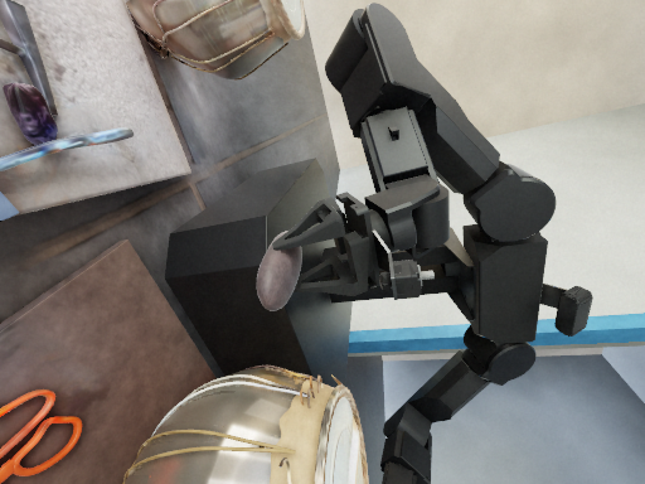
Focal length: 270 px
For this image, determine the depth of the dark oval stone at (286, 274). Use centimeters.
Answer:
Around 27.6 centimetres
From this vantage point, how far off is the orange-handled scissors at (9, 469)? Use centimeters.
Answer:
Around 27.8 centimetres
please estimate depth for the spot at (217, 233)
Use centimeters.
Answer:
Around 49.1 centimetres
